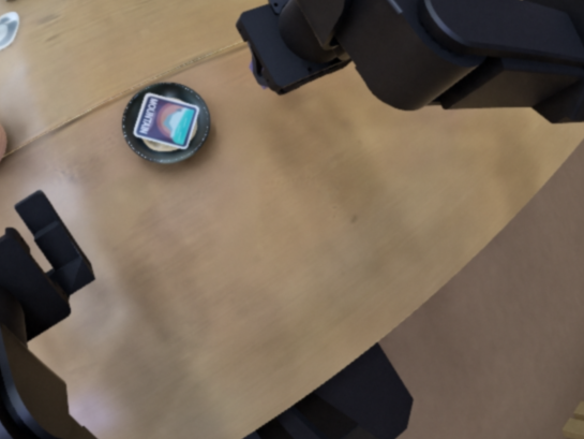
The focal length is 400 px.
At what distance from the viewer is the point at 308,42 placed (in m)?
0.26

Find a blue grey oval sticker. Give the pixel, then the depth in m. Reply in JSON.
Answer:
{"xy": [9, 23], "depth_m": 0.376}

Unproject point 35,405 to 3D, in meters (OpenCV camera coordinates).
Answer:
(-0.100, 0.074, 0.124)

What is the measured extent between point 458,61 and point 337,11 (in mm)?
72

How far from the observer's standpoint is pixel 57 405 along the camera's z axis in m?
0.14

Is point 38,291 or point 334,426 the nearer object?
point 38,291

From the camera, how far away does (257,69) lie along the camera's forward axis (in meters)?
0.35

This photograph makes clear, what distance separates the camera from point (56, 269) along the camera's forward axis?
0.719 feet

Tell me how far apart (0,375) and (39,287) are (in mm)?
78

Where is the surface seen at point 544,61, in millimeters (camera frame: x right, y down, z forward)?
(159, -96, 203)

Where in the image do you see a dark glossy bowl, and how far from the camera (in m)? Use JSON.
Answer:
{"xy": [135, 143], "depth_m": 0.387}

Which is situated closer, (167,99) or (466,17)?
(466,17)

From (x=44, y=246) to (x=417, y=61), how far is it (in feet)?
0.77

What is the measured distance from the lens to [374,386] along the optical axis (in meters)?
0.97

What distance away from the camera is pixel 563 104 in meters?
0.25

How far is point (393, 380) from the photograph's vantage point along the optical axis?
0.99 metres

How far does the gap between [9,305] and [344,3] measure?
0.24 metres

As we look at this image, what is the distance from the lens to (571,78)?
0.22m

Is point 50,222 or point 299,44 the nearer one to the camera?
point 50,222
